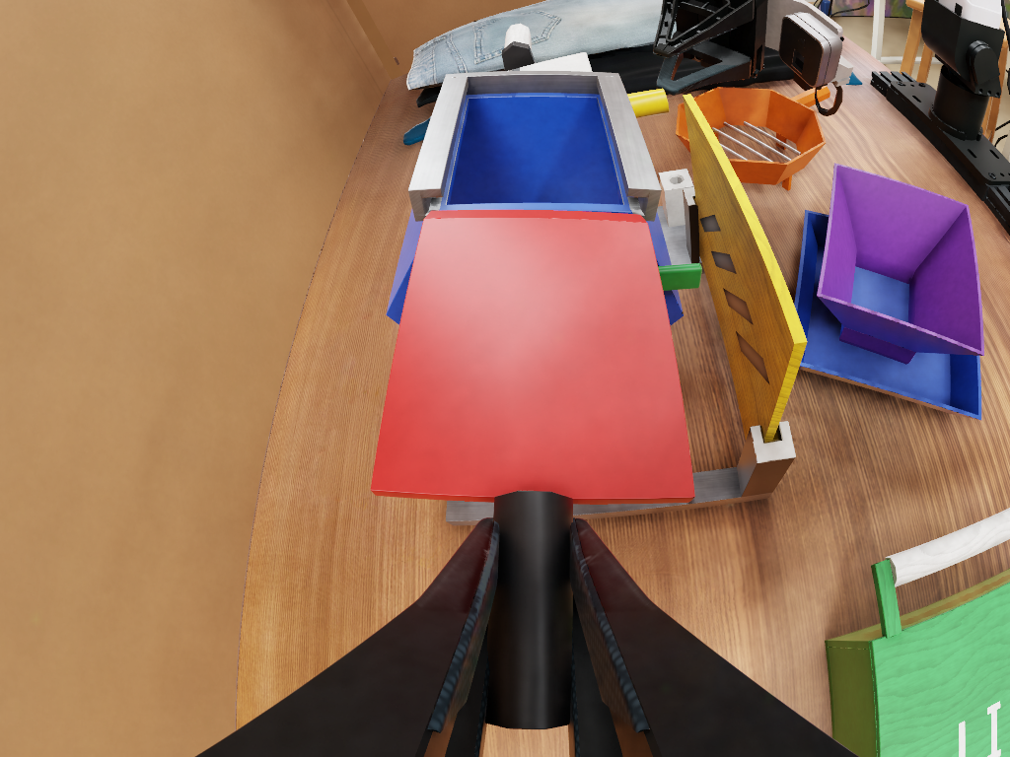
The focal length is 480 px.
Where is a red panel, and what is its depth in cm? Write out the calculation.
Pixel: (547, 417)
Endpoints: (372, 469), (692, 469)
Apparent span = 692 − 372 = 320 px
Actual span ≈ 7.0 cm
Depth = focal length × actual span / apparent span = 480 × 7.0 / 320 = 10.5 cm
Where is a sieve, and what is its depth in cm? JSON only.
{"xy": [748, 113], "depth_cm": 38.9}
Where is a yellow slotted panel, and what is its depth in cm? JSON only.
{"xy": [729, 247], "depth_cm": 21.8}
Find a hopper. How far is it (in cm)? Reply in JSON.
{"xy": [864, 227], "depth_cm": 27.3}
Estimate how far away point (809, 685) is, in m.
0.188
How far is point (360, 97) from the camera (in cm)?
69.1
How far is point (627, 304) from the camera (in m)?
0.121
